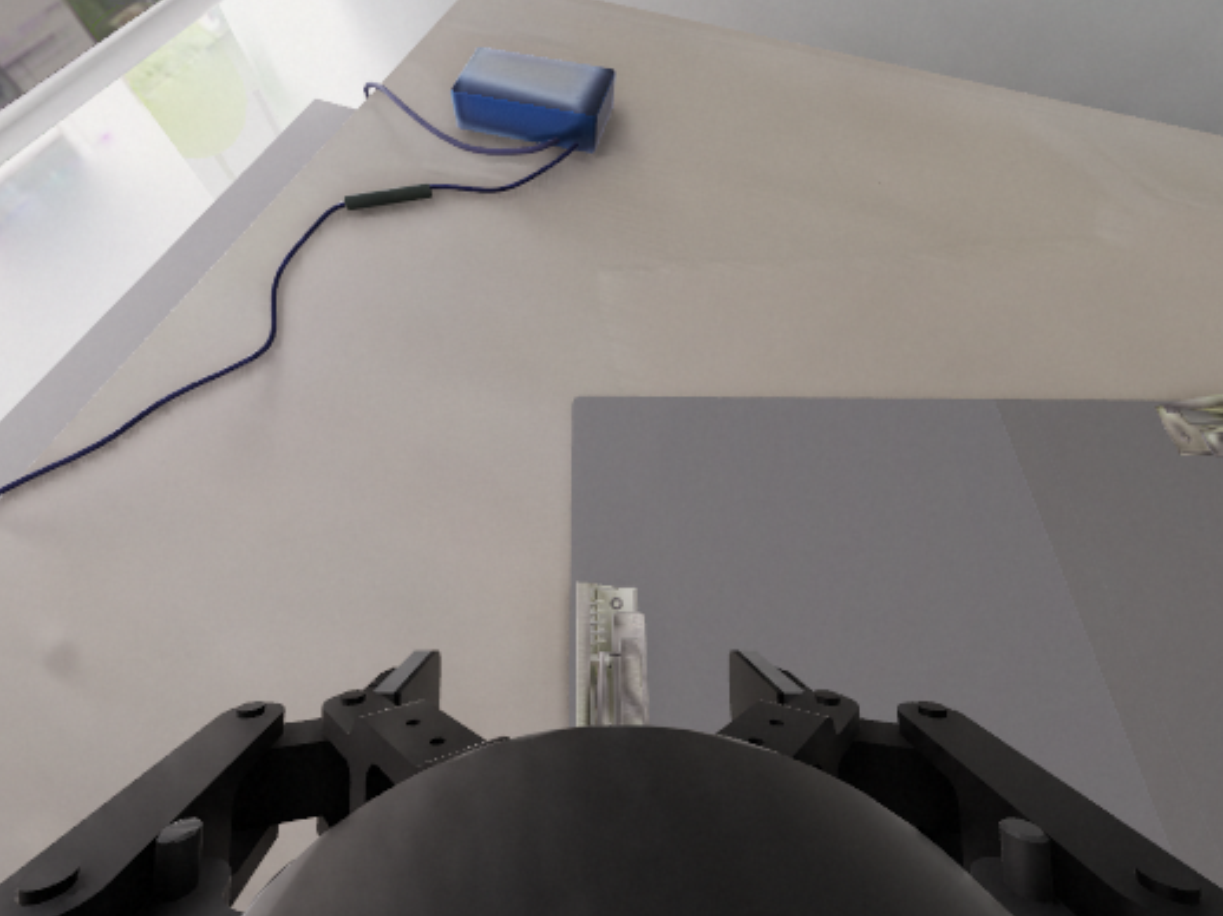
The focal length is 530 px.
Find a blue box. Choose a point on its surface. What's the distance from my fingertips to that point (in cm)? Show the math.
Where the fingertips would meet: pixel (584, 682), depth ≈ 16.1 cm
Blue box: pixel (482, 93), depth ≈ 36.8 cm
Ahead = object depth - fingertip depth = 36.8 - 16.1 = 20.7 cm
Right of the fingertips ≈ -6.6 cm
Down from the fingertips ≈ -31.7 cm
Total distance = √(ahead² + right² + down²) = √(20.7² + (-6.6)² + (-31.7)²) = 38.4 cm
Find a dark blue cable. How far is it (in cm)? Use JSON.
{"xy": [395, 194], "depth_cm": 35.4}
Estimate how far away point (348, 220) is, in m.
0.35
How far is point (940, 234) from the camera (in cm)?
34.9
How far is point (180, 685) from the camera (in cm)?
23.1
